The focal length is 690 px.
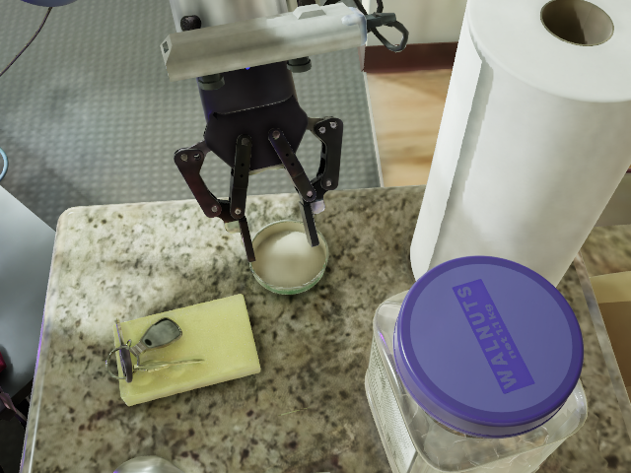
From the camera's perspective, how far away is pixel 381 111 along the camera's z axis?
6.730ft

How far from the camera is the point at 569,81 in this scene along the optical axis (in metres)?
0.39

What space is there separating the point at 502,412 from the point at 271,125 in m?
0.28

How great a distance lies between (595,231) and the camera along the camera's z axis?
802 millimetres

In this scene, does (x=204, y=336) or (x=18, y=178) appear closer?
(x=204, y=336)

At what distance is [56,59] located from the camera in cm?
217.7

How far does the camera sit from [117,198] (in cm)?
188.8

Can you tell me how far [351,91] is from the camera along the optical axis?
2097mm

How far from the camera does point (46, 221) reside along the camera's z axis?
1.85 metres

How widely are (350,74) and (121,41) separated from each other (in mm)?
737

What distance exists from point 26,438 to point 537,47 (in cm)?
48.6

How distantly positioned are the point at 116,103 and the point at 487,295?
1.83 metres

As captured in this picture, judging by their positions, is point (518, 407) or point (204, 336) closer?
point (518, 407)

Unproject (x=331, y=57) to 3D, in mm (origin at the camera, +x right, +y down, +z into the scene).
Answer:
(51, -561, 2175)

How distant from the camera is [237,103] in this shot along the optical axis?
0.52 metres

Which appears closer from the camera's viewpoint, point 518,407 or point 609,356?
point 518,407

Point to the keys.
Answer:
(155,334)

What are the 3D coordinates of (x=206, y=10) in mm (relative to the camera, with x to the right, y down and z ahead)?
(-78, -162, 500)
